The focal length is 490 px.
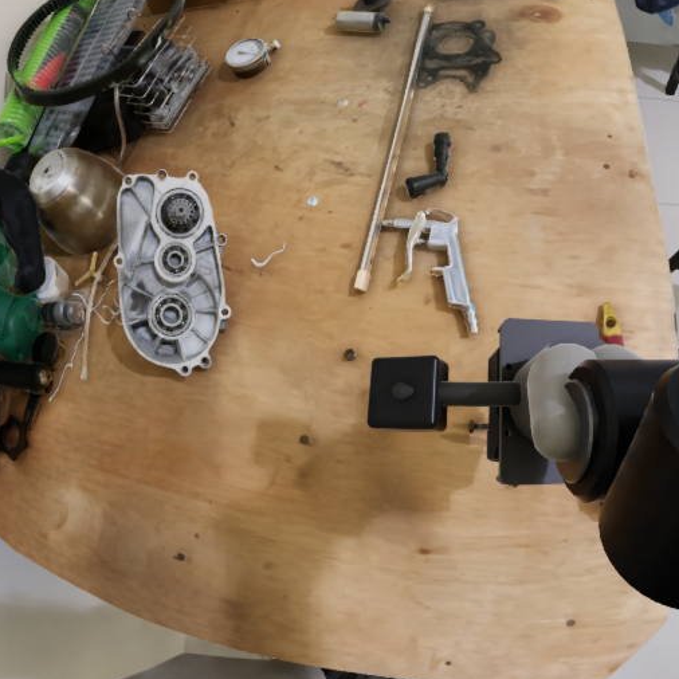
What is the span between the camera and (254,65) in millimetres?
580

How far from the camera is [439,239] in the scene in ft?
1.475

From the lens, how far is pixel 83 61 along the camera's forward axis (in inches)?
22.39

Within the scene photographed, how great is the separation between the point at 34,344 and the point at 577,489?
58.9 centimetres

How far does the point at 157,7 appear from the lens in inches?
28.10

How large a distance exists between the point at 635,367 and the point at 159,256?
16.30 inches

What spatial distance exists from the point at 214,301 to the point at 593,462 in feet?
1.303

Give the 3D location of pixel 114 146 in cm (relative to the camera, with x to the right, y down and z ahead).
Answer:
(-33.4, -25.6, 62.8)

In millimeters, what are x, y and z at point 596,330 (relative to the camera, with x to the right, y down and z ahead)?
(161, 0, 284)

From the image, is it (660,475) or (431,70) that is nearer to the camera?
(660,475)

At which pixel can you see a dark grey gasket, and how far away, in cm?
(435, 58), 53.3 cm

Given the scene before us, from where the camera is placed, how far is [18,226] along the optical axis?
0.495m

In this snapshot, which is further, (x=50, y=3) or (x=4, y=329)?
(x=50, y=3)

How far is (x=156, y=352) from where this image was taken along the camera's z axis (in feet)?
1.615

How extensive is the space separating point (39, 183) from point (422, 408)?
0.523 meters

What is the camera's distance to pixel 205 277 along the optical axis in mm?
477

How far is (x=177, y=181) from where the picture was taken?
1.467 ft

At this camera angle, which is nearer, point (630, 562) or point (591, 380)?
point (630, 562)
